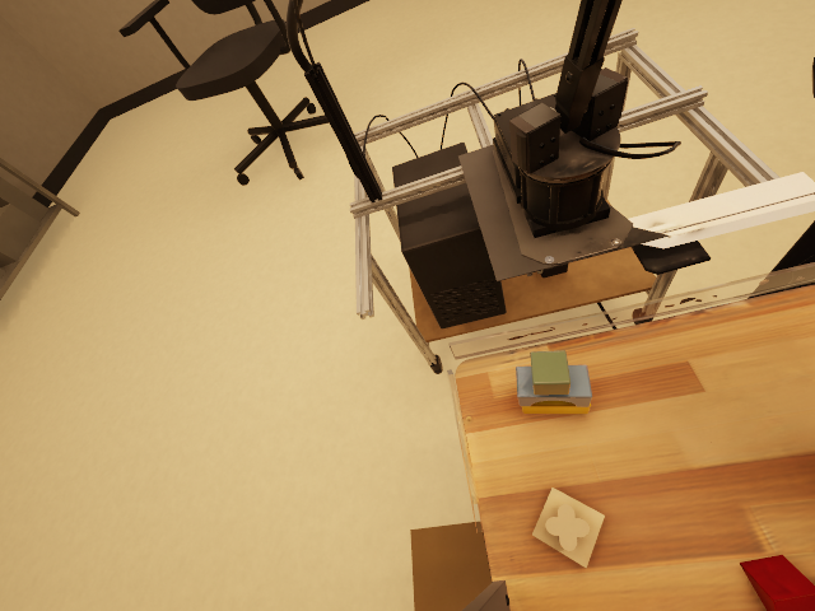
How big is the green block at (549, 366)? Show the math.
Real size ~ 3.6 cm
Edges: (549, 351), (551, 394)
Size in the image = sqrt((551 - 549)**2 + (394 - 351)**2) = 43 px
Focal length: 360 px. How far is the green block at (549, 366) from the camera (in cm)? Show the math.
Distance from the camera = focal length * real size / size in the image = 360 * 3.6 / 43 = 30.1 cm
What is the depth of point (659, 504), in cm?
29.4
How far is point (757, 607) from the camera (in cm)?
25.0
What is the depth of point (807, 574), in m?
0.250
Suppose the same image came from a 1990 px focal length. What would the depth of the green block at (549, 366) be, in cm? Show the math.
Distance from the camera = focal length * real size / size in the image = 1990 * 3.6 / 43 = 166.6 cm
